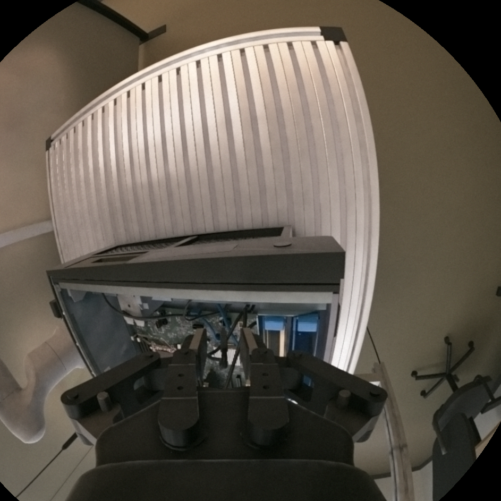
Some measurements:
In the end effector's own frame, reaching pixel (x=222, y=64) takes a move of 0.1 inches to the left, 15.2 inches up and 5.1 inches forward.
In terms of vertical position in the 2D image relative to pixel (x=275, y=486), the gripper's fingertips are further up.
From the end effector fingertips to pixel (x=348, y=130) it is 12.6 inches.
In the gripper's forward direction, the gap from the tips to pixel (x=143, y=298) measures 4.5 inches.
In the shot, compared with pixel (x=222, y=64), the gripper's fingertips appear lower.
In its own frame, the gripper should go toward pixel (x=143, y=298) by 4.0 inches to the left and 0.3 inches up.
